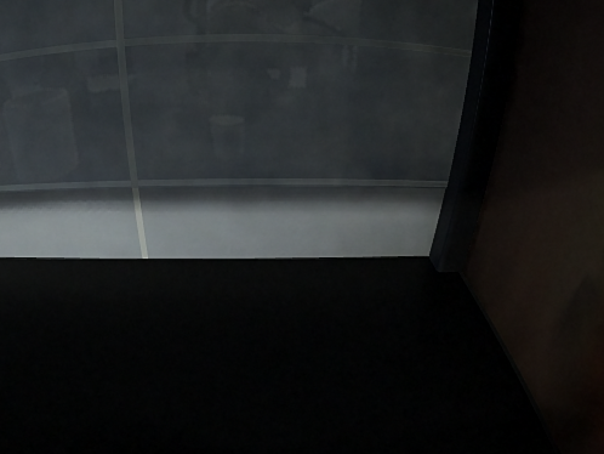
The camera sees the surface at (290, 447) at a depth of 21.3cm.
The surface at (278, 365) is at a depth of 26.2cm.
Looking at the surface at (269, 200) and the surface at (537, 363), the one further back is the surface at (269, 200).
